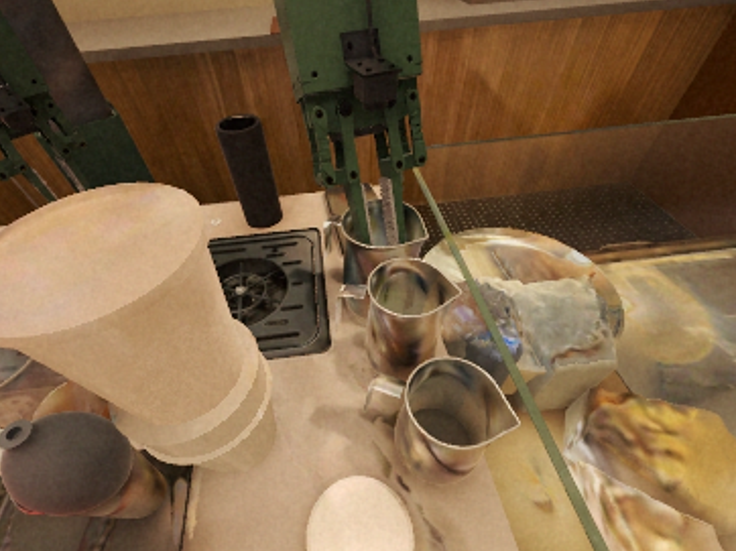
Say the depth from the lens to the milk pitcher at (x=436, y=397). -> 10.7 inches
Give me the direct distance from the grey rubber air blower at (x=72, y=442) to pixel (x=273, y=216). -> 13.5 inches
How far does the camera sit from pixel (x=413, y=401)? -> 10.5 inches
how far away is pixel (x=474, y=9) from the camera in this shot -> 57.7 inches
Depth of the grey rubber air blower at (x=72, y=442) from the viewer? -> 5.8 inches
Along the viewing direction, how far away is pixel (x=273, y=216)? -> 17.8 inches
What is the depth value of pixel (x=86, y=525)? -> 8.3 inches
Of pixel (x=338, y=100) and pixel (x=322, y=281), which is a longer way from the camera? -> Pixel (x=322, y=281)
